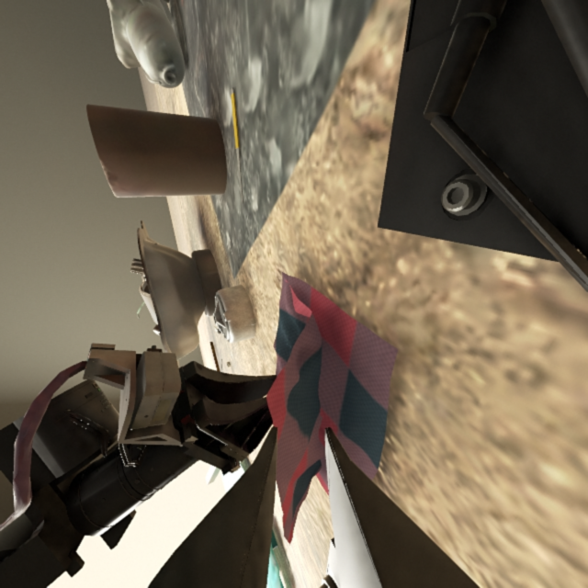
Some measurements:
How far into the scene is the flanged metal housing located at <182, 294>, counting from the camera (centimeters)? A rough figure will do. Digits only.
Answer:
56
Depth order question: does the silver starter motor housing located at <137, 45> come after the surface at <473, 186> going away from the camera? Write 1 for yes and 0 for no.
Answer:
1
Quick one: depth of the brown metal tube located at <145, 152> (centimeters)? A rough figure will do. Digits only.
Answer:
30
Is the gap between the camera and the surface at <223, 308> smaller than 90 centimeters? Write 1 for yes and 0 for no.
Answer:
1
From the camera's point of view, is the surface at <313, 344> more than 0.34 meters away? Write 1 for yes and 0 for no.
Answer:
0
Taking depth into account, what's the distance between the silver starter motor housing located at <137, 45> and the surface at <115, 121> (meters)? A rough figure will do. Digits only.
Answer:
0.26
